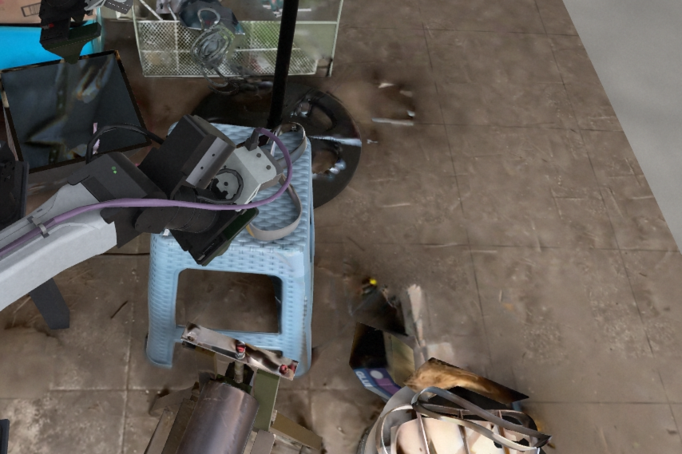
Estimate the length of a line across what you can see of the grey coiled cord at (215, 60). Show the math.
Actual size ≈ 23.4 cm
Edges: (203, 8), (224, 94)
Size in pixels = √((224 - 203)² + (94 - 8)²) = 89 px
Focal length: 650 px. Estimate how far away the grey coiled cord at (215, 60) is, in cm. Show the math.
Depth = focal length × actual size / size in pixels = 650 × 23.4 / 89 = 170.9 cm
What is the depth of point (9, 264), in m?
0.563
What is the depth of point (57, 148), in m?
1.754
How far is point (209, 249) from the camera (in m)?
0.805
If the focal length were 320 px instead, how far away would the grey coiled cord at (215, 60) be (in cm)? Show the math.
Depth = focal length × actual size / size in pixels = 320 × 23.4 / 89 = 84.1 cm
